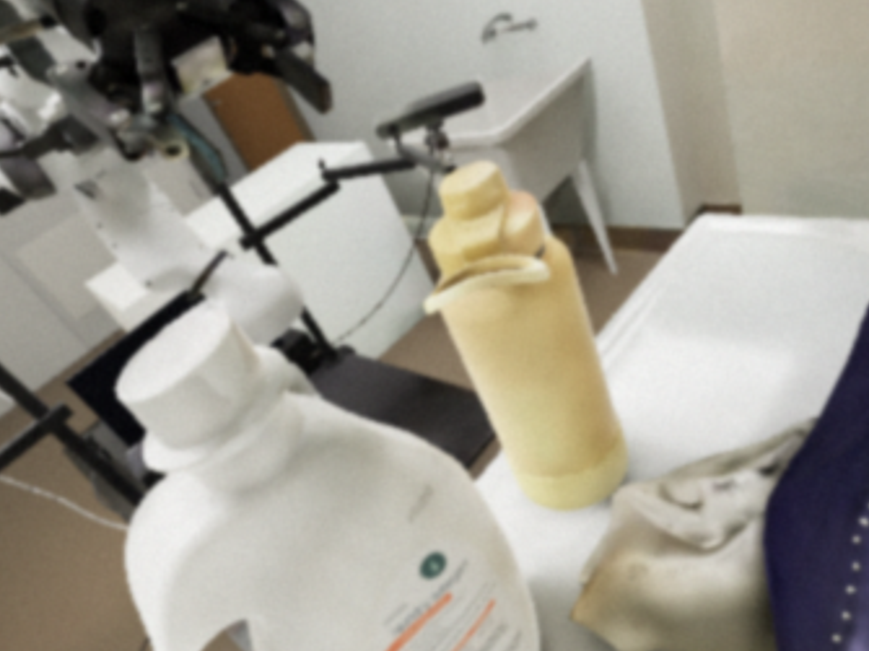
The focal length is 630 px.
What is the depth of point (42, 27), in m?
0.383
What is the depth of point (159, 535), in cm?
26.2
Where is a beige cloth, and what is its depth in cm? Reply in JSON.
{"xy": [693, 522], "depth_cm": 39.3}
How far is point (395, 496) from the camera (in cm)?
28.6
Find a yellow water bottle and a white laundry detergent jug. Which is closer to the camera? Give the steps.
Yellow water bottle: at (571, 457), depth ≈ 44.6 cm
White laundry detergent jug: at (369, 535), depth ≈ 28.0 cm
Comparison: 28.0 < 44.6
Answer: white laundry detergent jug
